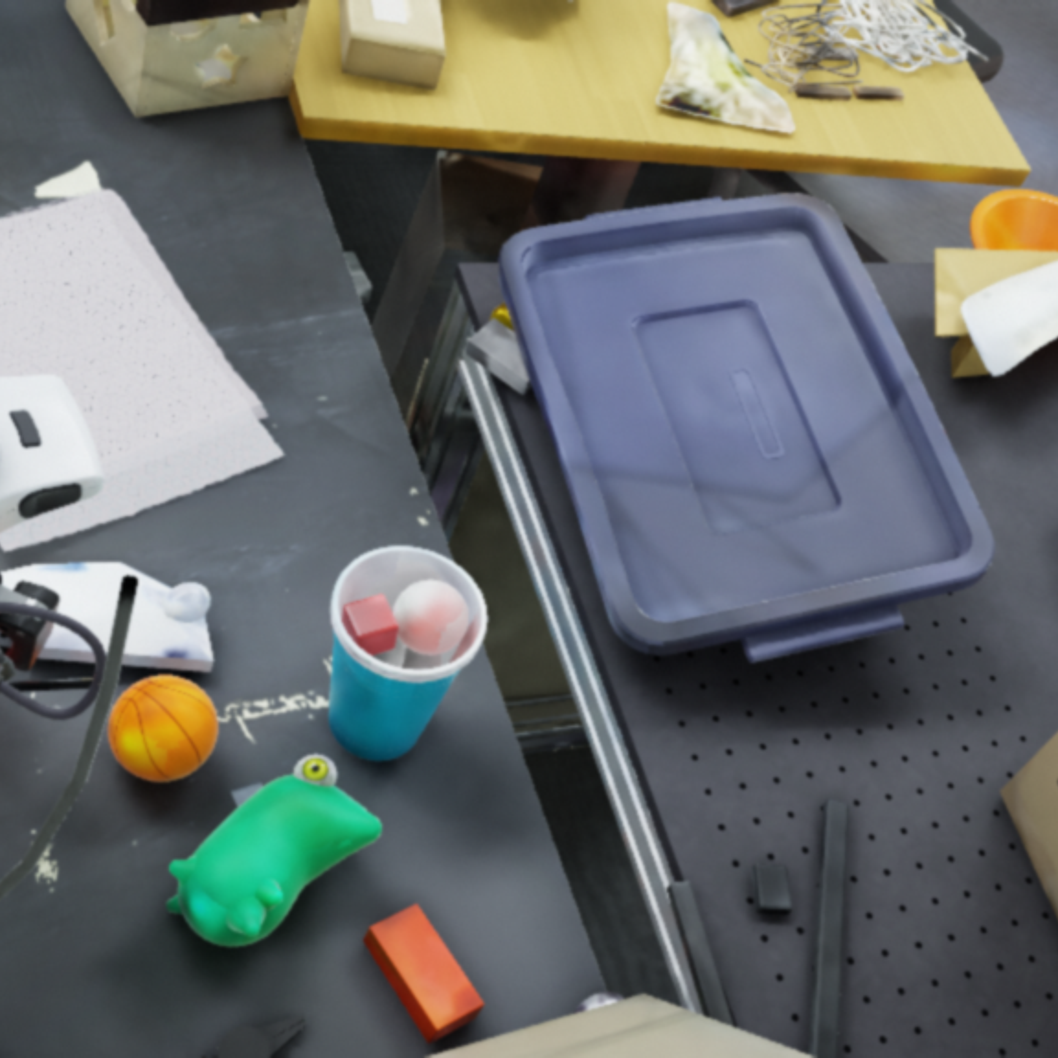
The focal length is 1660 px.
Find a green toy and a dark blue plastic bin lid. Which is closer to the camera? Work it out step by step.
Green toy: at (254, 889), depth ~ 92.4 cm
Dark blue plastic bin lid: at (754, 430), depth ~ 117.2 cm
Compare the depths: 92.4 < 117.2
Closer: green toy
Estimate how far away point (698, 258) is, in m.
1.244
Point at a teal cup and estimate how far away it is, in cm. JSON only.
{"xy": [368, 704], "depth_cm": 100.9}
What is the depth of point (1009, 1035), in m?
1.014
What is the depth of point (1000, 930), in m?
1.058
